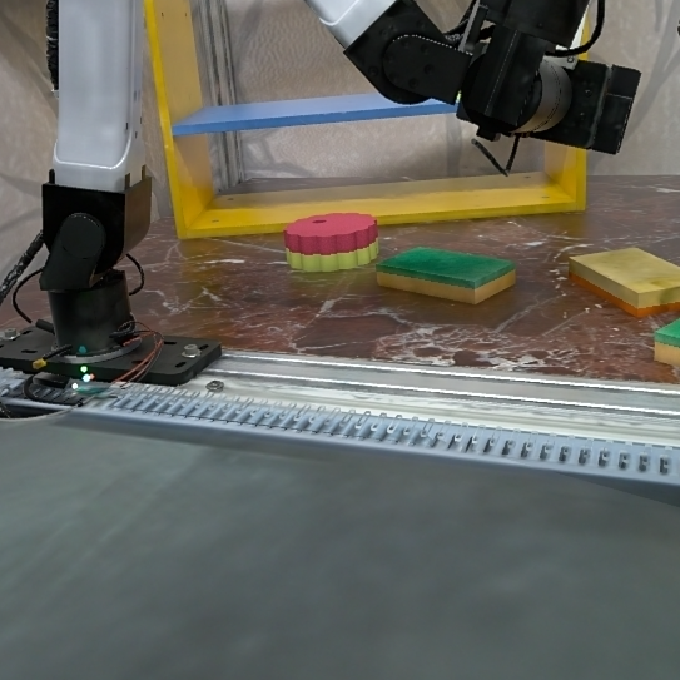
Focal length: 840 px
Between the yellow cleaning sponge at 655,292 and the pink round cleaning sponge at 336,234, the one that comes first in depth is the yellow cleaning sponge.
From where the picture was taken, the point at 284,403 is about 59.4 cm away.
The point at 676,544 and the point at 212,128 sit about 76.1 cm from each other.
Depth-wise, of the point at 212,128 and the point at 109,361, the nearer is the point at 109,361.
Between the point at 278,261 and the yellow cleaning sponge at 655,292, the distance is 41.2 cm.
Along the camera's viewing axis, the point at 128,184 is 62.0 cm out.
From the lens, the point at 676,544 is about 41.5 cm away.
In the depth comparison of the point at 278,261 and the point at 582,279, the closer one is the point at 582,279.
